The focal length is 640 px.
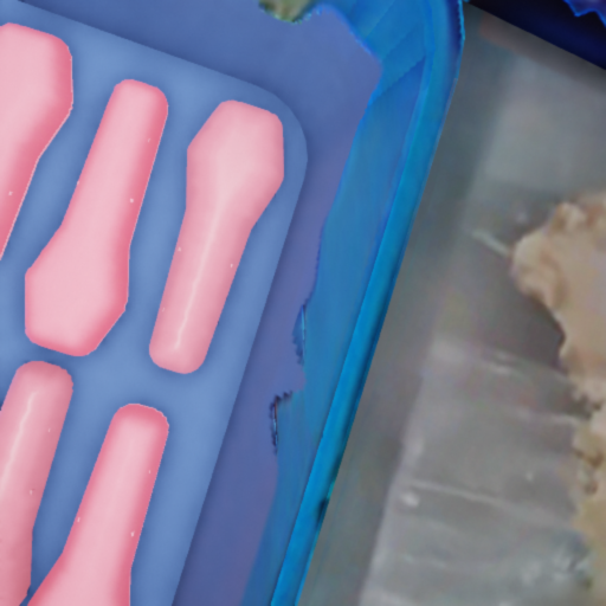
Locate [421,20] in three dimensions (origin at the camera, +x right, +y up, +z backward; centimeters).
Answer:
(2.6, 6.2, -14.0)

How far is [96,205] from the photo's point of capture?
17.7 cm

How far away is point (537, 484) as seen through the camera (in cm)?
20.5

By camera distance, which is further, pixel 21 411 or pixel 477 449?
pixel 477 449

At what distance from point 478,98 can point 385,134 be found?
0.230ft

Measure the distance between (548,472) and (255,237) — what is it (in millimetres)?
119

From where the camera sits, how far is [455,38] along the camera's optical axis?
0.454ft

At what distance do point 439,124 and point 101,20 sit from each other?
10.9cm

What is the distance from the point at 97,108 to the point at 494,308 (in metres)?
0.136

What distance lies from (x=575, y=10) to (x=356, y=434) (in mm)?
138

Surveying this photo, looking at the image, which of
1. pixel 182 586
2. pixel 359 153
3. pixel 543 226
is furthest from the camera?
pixel 543 226

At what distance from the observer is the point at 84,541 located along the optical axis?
17.7 cm

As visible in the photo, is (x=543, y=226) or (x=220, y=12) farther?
(x=543, y=226)

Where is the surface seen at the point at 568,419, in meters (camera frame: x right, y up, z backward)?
(0.085, -0.037, -0.206)

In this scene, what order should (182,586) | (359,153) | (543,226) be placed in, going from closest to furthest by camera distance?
(359,153), (182,586), (543,226)

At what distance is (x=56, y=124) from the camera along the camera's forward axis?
184mm

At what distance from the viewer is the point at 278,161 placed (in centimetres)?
18.7

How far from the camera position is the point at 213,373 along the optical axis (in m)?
0.191

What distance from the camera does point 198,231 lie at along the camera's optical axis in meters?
0.181

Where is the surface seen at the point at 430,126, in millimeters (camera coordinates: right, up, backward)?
(27, 38, -138)

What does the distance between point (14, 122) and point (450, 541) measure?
0.585 feet

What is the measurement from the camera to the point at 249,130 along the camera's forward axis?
0.182 meters

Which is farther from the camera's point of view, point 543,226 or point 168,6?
point 543,226
